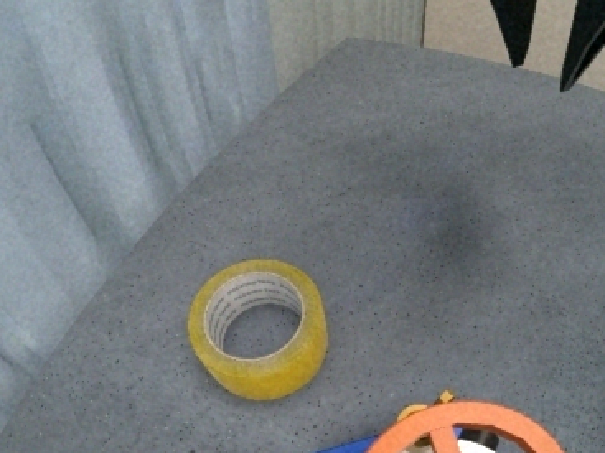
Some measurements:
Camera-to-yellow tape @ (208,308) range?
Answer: ~318 mm
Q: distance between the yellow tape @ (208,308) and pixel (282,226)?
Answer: ~143 mm
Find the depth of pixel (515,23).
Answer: ~193 mm
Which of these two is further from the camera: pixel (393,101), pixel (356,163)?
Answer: pixel (393,101)
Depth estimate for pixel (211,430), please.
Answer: ~292 mm
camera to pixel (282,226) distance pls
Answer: ~433 mm
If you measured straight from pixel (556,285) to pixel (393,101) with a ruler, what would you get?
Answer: ~367 mm
